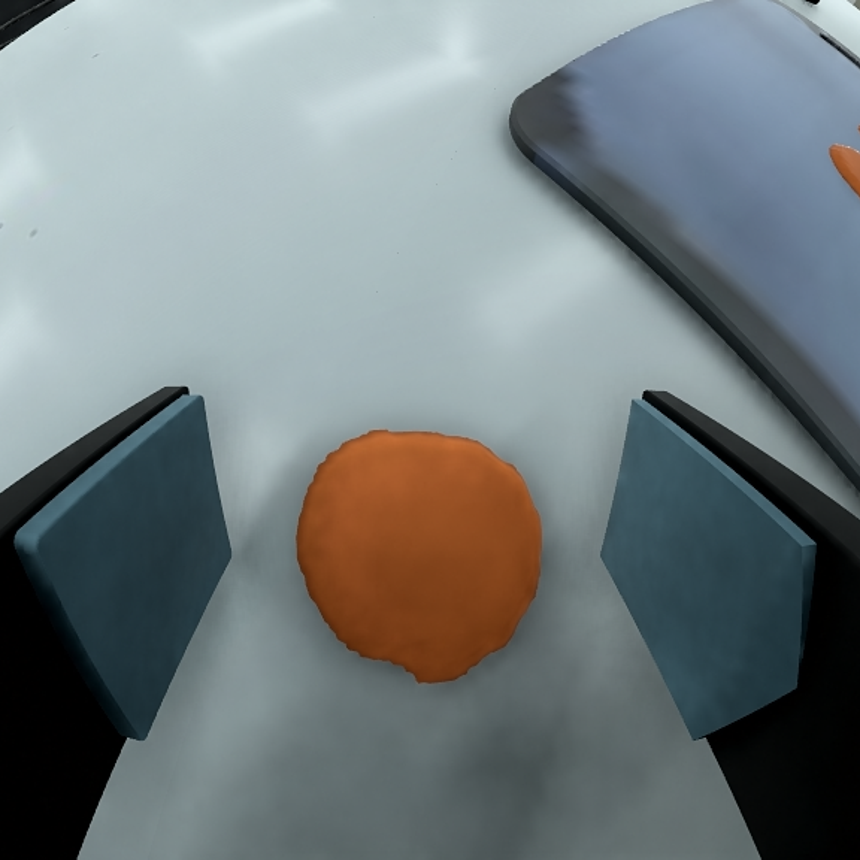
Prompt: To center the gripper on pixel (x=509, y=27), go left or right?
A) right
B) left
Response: A

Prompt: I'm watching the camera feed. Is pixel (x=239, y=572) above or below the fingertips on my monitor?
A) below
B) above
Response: A

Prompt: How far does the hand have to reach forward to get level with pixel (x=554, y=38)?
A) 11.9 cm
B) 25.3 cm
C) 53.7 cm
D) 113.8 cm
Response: A

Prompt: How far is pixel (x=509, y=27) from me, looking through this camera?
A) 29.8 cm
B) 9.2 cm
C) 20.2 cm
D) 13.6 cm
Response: D

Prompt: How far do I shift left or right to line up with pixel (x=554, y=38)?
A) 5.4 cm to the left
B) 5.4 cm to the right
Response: B

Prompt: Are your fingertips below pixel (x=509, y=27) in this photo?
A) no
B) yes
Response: B

